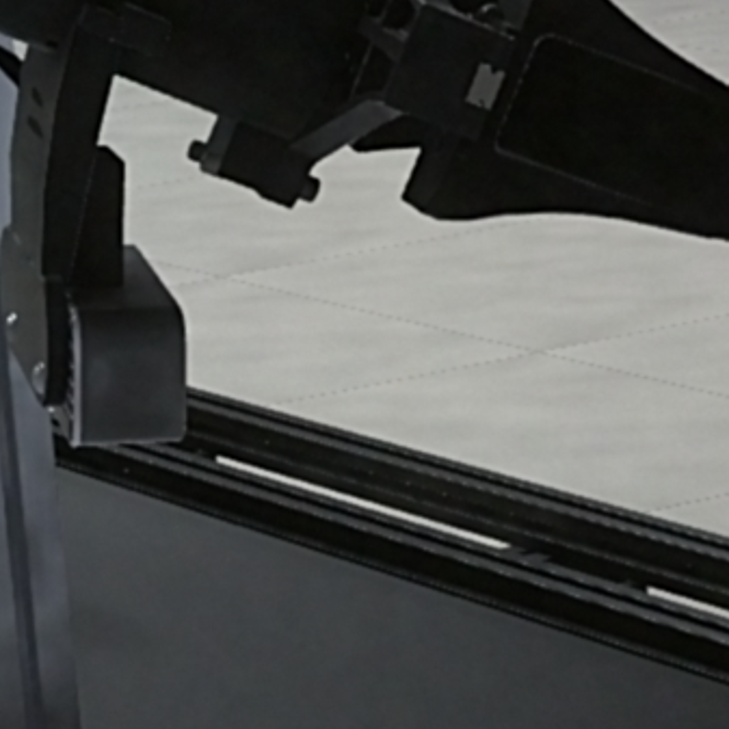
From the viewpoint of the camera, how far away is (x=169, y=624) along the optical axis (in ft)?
5.737

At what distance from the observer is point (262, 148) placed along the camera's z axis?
0.910 m

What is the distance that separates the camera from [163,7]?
0.885 m

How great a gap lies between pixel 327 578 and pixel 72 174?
91.5 cm

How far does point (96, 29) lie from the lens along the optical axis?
878 mm

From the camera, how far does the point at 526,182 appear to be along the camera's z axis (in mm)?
881

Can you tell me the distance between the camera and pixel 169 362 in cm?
87.8

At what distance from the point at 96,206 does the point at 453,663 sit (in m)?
0.779

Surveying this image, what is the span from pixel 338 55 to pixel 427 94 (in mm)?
46

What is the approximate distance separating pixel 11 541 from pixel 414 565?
0.372 meters

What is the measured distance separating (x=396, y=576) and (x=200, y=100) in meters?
0.893

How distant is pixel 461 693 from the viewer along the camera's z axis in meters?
1.621

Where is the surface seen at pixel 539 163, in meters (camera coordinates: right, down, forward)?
(0.033, -0.037, 0.892)

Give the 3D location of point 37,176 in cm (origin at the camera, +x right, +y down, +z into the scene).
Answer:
(-6.1, -3.5, 89.9)

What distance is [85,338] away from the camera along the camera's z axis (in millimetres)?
875

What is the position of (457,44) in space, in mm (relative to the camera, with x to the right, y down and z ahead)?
(16, -57, 849)

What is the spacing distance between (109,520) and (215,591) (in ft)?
0.467

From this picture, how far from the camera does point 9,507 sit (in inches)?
56.42
